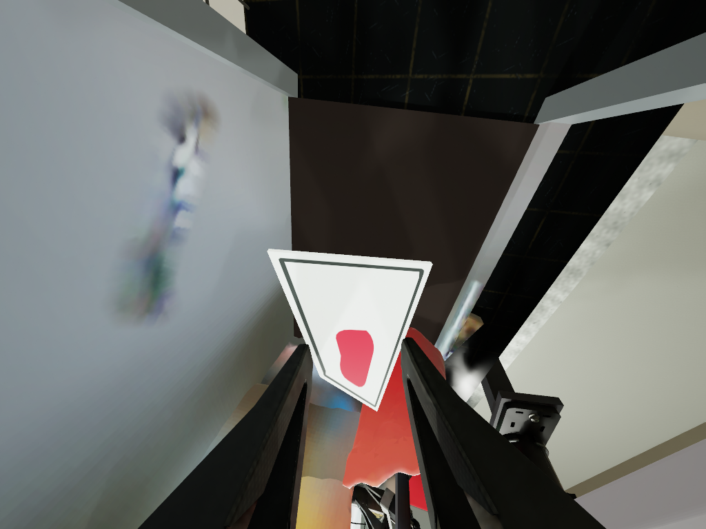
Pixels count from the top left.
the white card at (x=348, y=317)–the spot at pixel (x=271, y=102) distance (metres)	0.198
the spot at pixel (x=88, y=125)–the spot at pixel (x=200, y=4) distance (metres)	0.082
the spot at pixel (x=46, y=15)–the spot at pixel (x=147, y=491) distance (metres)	0.247
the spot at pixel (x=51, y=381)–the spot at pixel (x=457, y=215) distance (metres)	0.284
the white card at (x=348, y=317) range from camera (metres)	0.084
